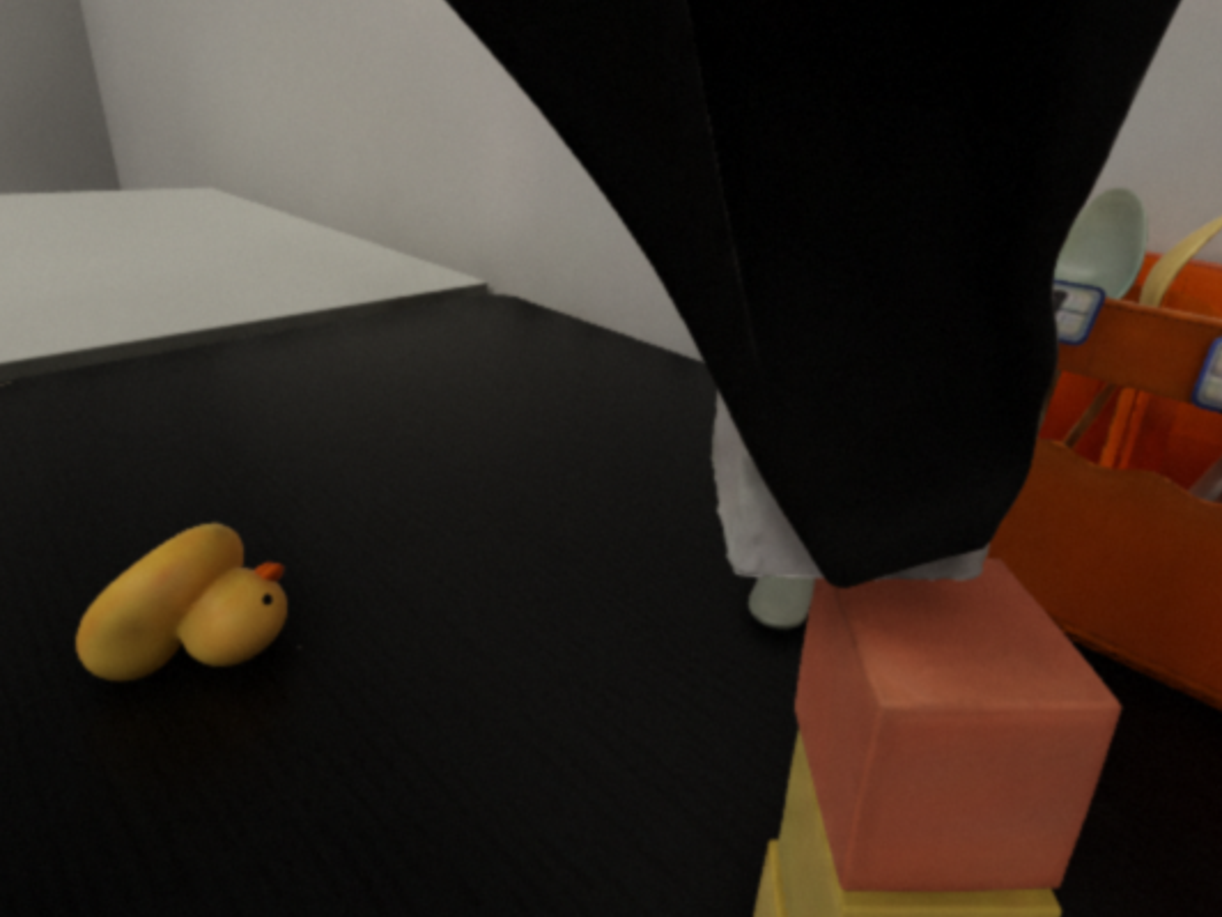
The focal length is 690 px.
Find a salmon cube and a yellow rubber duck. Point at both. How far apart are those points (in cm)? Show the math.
Salmon cube: at (947, 794), depth ≈ 9.6 cm
Yellow rubber duck: at (212, 580), depth ≈ 21.2 cm
Offset in the image plane ≈ 18.6 cm
Depth offset = 21.2 − 9.6 = 11.6 cm
Distance = √(offset in the image plane² + depth offset²) = √(18.6² + 11.6²) = 21.9 cm
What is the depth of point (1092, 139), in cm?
5.0
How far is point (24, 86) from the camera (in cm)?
123.2
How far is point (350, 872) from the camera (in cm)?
16.3
